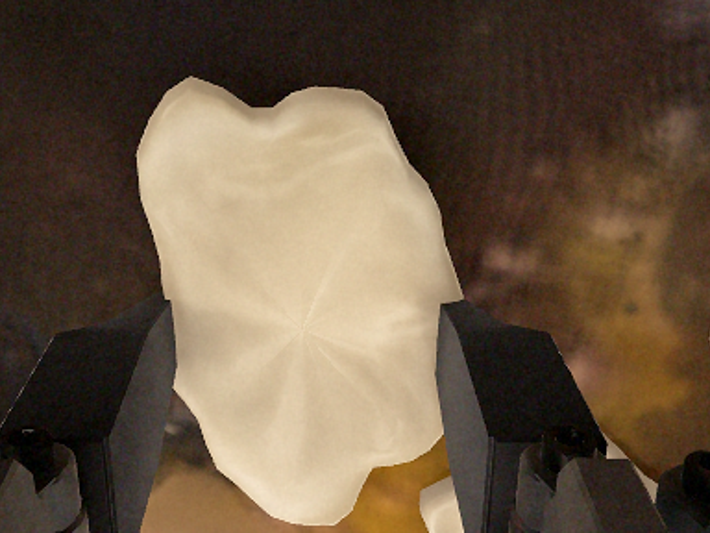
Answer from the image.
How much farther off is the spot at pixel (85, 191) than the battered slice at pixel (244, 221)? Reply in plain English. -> Close to 0.8 inches.
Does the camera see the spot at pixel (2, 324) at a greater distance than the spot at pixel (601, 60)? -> yes
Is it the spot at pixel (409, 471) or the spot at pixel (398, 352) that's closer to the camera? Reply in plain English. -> The spot at pixel (398, 352), by the look of it.
